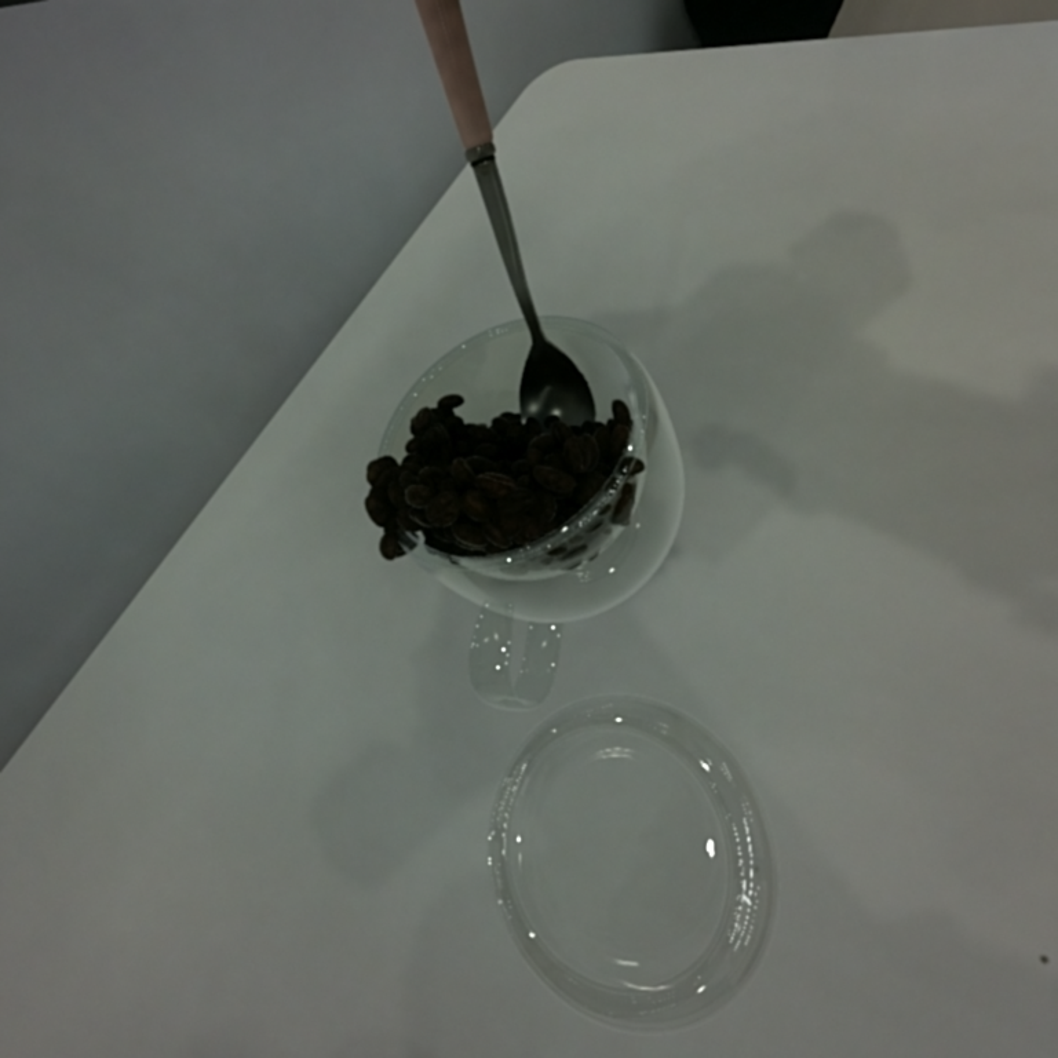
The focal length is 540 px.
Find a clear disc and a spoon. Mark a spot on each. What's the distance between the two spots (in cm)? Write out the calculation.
Clear disc: at (588, 849), depth ≈ 17.9 cm
Spoon: at (551, 386), depth ≈ 18.7 cm
Offset in the image plane ≈ 15.5 cm
Depth offset = 18.7 - 17.9 = 0.8 cm
Distance = √(offset in the image plane² + depth offset²) = √(15.5² + 0.8²) = 15.5 cm
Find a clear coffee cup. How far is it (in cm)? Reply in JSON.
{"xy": [595, 576], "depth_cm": 15.5}
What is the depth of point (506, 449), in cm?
18.4
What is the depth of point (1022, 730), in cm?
15.0
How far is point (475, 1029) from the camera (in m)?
0.17
